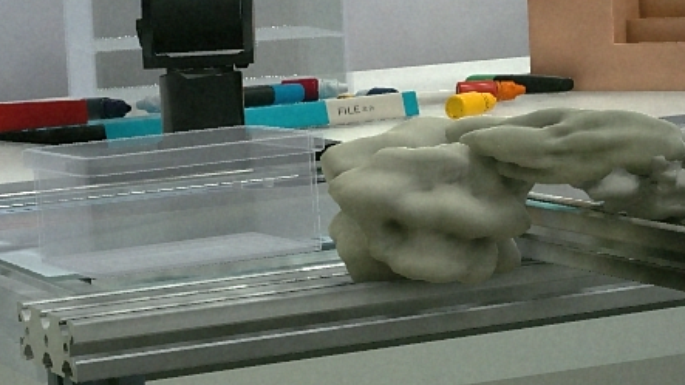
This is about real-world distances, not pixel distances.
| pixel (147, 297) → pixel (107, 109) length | 0.95 meters |
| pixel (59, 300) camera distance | 1.35 meters |
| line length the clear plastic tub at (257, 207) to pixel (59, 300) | 0.11 meters |
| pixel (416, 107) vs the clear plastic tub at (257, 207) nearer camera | the clear plastic tub at (257, 207) |
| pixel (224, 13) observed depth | 1.90 meters |
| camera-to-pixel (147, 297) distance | 1.34 meters |
